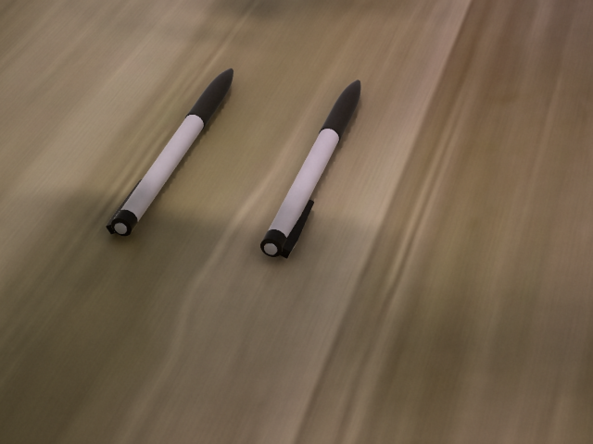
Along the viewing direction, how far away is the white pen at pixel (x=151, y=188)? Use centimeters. 55.5 cm
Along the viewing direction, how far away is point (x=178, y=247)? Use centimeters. 53.0 cm
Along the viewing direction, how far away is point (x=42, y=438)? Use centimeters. 44.1 cm
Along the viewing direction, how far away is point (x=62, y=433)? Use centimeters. 44.2 cm
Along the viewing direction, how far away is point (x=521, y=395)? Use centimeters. 44.0 cm
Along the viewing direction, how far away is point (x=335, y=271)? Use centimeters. 50.8 cm
